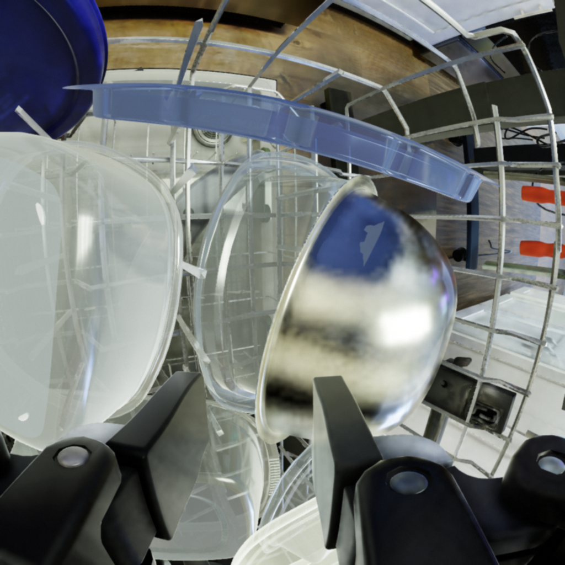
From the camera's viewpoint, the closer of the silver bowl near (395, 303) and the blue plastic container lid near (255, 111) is the blue plastic container lid.
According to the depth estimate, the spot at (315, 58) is 753 mm from the camera.
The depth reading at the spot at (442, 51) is 814 mm.
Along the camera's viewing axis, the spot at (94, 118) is 416 mm out.
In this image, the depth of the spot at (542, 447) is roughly 23 mm.
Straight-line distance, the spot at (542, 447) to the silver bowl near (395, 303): 100 mm.
